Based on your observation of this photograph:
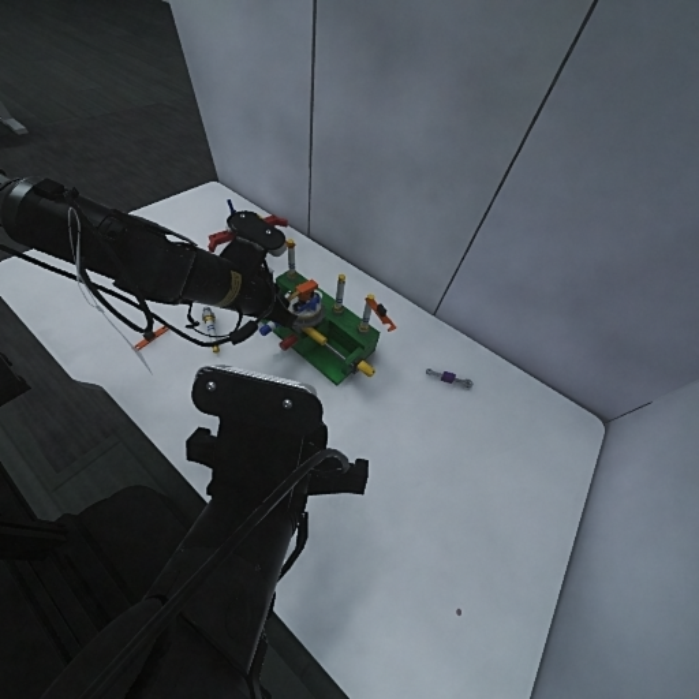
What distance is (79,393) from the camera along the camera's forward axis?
1.28 metres

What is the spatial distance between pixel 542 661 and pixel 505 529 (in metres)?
0.15

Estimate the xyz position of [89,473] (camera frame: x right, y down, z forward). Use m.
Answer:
(-0.946, 0.449, 1.123)

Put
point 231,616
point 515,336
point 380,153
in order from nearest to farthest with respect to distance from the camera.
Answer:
point 231,616 < point 380,153 < point 515,336

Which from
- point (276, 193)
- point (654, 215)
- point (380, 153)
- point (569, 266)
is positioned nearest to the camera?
point (654, 215)

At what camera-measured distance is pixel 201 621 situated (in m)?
0.12

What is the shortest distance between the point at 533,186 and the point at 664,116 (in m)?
0.14

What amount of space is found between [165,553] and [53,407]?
0.85 meters

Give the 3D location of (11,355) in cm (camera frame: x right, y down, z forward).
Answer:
(-147.7, 2.7, 134.9)

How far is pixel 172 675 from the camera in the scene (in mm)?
103

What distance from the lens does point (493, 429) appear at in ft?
1.88

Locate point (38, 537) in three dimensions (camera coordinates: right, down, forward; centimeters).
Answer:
(-38.4, 23.2, 38.2)

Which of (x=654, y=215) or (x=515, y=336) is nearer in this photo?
(x=654, y=215)

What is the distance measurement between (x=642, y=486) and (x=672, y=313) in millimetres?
251

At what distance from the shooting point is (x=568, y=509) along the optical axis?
50.5cm

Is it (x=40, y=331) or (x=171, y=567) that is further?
(x=40, y=331)

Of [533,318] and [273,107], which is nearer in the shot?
[533,318]

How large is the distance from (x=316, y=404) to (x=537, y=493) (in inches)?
20.24

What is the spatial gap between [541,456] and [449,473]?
179 mm

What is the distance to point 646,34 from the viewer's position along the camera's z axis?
309mm

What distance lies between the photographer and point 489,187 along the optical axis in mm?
482

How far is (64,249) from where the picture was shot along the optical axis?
24.4 centimetres

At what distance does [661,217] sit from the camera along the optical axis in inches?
15.22
